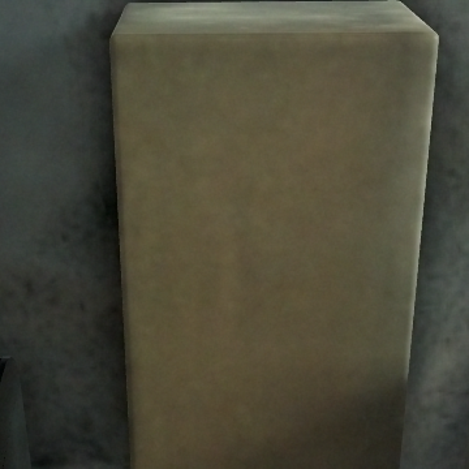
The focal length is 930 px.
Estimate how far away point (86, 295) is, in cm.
9.3
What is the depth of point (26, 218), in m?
0.090
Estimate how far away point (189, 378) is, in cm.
7.9
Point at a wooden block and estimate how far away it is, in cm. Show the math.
Location: (323, 228)
Opposite edges: (118, 234), (420, 234)
Size in pixels = 420 − 118 = 302 px
Physical size ≈ 2.4 cm
Distance from the camera = focal length × physical size / size in pixels = 930 × 2.4 / 302 = 7.4 cm
